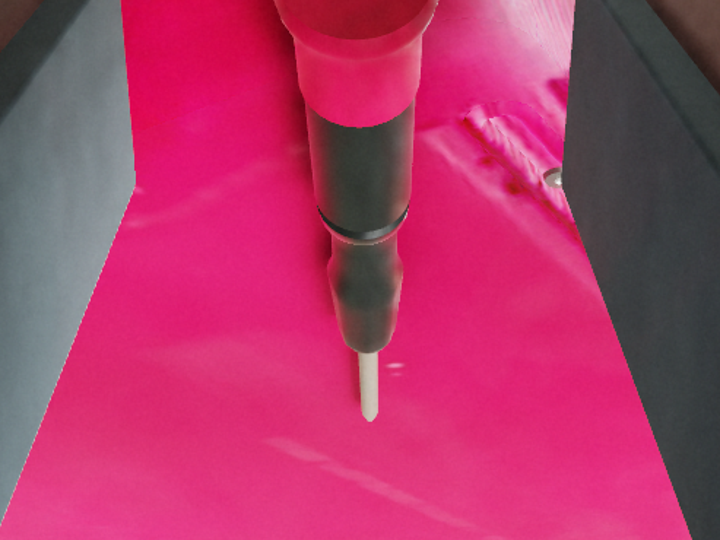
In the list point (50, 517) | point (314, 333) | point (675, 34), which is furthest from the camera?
point (50, 517)

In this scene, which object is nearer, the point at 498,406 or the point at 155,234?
the point at 155,234

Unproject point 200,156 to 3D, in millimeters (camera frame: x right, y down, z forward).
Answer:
(-18, -13, 151)

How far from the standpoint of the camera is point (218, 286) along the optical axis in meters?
0.182

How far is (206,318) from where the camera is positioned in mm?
192

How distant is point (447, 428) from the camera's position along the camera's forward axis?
0.237 meters

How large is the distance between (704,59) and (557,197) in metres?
0.081

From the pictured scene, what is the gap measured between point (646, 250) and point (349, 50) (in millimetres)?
39

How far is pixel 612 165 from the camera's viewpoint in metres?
0.090

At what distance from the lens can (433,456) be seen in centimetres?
25.2

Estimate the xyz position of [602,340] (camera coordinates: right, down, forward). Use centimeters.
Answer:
(3.8, 1.1, 20.1)

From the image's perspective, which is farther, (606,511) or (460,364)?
(606,511)

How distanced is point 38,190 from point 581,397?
6.24 inches

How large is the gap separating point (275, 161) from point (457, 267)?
3.7 centimetres

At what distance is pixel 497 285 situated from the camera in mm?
183

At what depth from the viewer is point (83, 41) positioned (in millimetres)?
92

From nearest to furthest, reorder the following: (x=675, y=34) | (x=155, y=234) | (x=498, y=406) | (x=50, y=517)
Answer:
1. (x=675, y=34)
2. (x=155, y=234)
3. (x=498, y=406)
4. (x=50, y=517)

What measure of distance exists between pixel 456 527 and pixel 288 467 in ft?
0.197

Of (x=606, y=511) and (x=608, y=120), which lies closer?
(x=608, y=120)

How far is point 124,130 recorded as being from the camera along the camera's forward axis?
0.108 meters

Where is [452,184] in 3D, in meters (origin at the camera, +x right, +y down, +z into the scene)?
(0.011, -0.010, 0.157)

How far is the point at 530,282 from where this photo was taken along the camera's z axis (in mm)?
182
